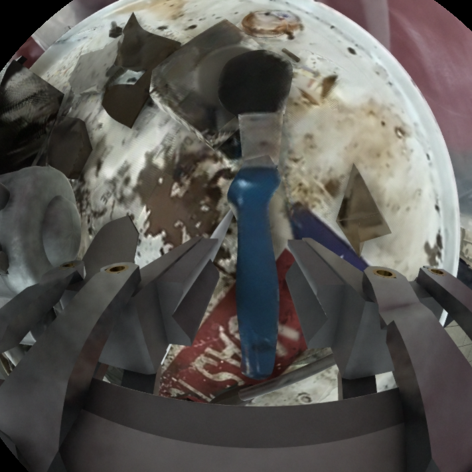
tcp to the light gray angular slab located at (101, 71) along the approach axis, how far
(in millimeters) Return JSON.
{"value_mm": 44}
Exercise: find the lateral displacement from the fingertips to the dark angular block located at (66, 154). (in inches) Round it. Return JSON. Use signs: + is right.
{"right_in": -6}
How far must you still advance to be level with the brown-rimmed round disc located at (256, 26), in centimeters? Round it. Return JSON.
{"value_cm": 5}
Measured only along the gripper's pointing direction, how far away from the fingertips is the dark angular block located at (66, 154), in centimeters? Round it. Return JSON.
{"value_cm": 2}
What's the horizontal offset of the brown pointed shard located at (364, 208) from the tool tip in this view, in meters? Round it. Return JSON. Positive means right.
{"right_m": 0.06}
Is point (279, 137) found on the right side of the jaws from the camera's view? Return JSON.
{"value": true}
